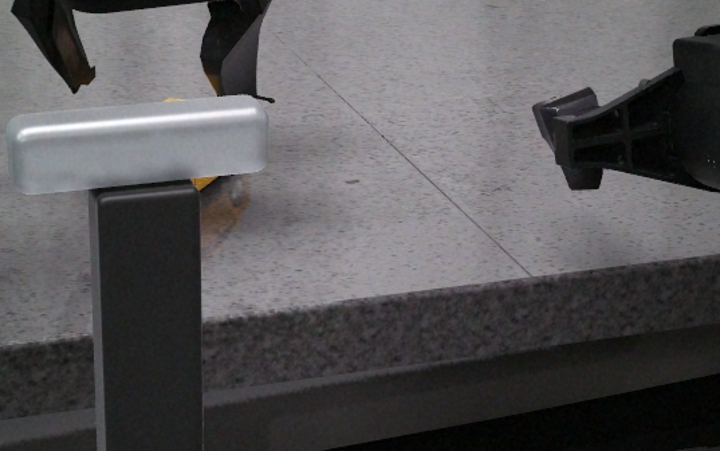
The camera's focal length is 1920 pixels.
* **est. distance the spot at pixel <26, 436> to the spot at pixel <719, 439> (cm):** 37.5
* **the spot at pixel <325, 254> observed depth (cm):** 92.6
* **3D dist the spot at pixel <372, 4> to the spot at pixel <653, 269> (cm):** 47.0
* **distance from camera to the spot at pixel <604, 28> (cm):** 129.4
